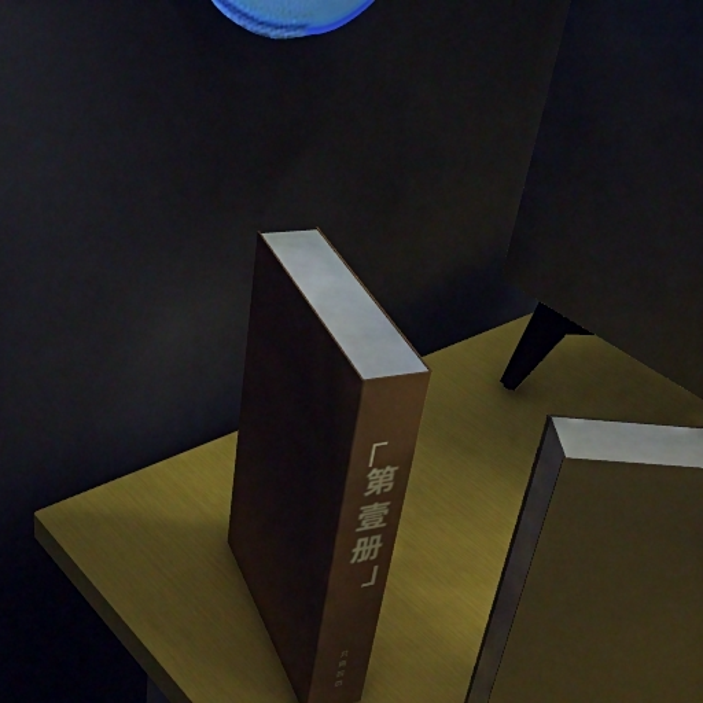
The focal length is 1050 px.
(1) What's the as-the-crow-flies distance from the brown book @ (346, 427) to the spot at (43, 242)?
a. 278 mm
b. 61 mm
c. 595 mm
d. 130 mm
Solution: a
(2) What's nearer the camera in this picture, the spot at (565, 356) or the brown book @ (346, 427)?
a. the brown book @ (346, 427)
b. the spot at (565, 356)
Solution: a
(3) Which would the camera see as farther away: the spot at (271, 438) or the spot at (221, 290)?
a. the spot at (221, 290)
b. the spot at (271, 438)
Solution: a
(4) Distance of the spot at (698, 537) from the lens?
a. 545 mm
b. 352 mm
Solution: a
